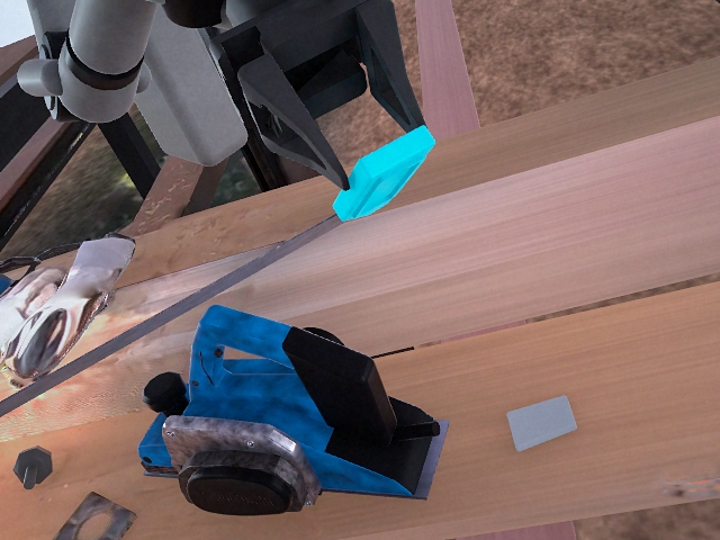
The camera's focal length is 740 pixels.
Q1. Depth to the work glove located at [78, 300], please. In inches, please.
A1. 32.4 inches or so.

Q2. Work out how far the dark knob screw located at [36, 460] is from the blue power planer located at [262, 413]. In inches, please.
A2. I'd say 11.3 inches.

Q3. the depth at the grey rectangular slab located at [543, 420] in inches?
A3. The depth is 22.3 inches.

